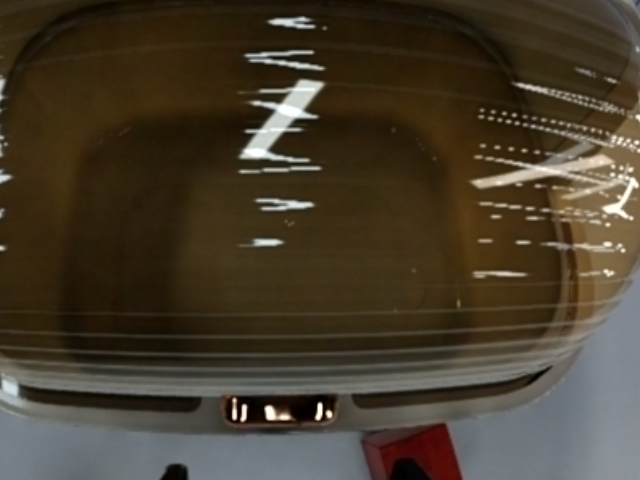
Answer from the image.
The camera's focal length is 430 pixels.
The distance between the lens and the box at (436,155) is 93 mm.
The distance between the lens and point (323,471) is 276 mm.
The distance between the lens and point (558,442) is 308 mm.
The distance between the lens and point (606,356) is 343 mm.
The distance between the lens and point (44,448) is 246 mm.
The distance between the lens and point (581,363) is 336 mm.
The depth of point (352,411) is 165 mm.
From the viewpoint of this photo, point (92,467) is 249 mm away.
